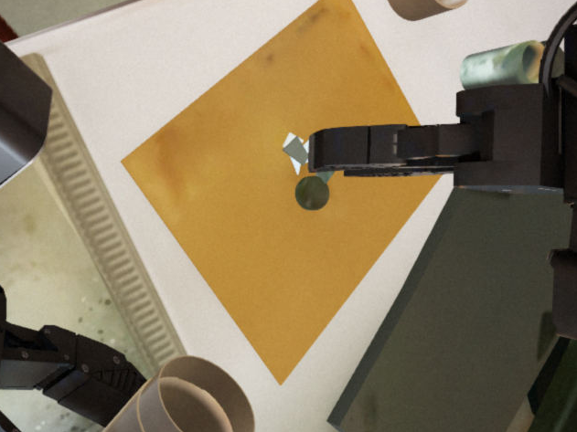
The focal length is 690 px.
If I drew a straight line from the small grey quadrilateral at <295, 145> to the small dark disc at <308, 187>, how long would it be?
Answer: roughly 3.3 cm
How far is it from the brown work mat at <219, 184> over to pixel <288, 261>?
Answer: roughly 8.1 cm
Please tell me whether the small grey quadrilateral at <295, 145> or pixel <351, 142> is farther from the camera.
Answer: the small grey quadrilateral at <295, 145>
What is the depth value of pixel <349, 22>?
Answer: roughly 54.2 cm
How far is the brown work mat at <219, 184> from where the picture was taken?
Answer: roughly 48.3 cm
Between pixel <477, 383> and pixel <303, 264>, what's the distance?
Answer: roughly 20.8 cm
